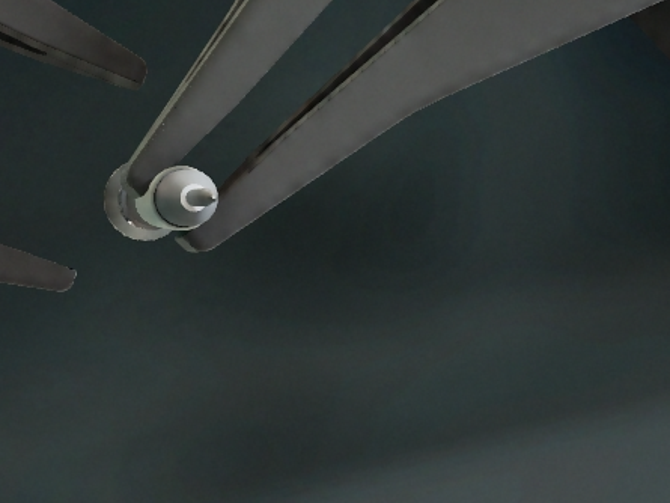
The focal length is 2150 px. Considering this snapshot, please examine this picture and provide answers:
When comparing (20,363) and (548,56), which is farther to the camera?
(548,56)

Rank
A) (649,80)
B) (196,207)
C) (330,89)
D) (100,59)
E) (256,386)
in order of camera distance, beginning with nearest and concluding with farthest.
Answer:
(196,207) → (330,89) → (100,59) → (256,386) → (649,80)

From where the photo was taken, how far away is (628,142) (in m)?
0.486

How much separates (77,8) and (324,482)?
0.162 meters

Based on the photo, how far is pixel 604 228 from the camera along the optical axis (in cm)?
47.1

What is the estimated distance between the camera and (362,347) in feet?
1.444

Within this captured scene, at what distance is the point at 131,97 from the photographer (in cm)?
49.5

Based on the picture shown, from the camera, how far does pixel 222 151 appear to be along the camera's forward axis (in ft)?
1.591

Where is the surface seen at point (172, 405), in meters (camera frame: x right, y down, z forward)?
(-0.032, 0.031, 0.428)

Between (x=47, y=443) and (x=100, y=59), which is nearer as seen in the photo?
(x=100, y=59)

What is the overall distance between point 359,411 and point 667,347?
0.207ft

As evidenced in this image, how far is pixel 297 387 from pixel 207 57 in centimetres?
17.0

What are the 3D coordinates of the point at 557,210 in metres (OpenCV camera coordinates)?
(0.049, -0.009, 0.474)

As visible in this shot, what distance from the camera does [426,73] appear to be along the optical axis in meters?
0.262

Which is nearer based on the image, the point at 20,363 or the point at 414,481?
the point at 414,481

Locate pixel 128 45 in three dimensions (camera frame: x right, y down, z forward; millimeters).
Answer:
(-48, -48, 505)

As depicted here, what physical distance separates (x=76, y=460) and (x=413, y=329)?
7.7 cm

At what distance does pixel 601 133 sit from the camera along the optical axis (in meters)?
0.488

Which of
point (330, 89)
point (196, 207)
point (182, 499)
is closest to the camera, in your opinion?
point (196, 207)

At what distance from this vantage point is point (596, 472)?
1.313ft

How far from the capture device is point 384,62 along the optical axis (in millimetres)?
262

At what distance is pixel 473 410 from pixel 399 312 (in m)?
0.044

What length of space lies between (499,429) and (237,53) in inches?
6.34
